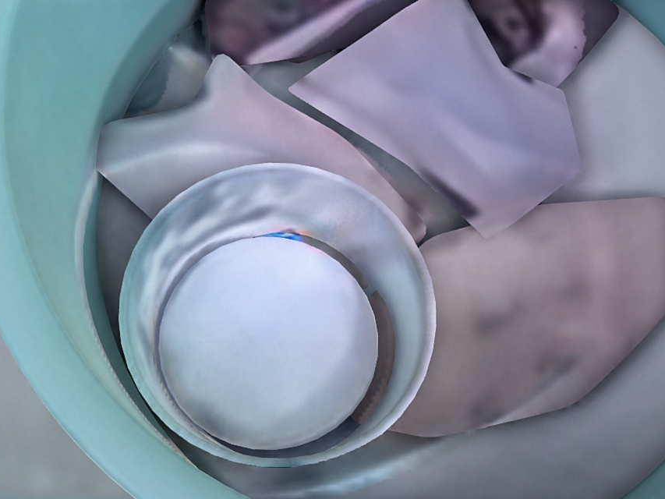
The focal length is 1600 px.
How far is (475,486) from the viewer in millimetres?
623

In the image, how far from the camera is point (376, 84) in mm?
631

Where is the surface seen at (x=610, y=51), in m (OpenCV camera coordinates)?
(0.119, -0.085, 0.682)

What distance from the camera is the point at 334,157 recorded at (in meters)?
0.64

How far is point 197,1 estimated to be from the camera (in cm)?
67.4

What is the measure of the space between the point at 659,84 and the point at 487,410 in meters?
0.17

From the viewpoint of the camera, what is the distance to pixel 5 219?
50.4 centimetres

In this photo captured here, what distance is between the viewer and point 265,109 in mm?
635

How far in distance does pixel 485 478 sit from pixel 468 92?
15.2 centimetres

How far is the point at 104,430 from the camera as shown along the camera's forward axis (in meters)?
0.48

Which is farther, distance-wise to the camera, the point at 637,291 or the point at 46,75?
the point at 637,291

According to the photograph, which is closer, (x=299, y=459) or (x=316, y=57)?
(x=299, y=459)

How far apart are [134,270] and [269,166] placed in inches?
2.48

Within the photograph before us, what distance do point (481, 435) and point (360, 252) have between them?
8.7 cm

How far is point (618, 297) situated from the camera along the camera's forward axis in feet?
2.06

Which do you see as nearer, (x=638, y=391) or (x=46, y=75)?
(x=46, y=75)

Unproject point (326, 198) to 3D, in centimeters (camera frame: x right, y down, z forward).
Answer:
(-0.2, -1.9, 60.2)
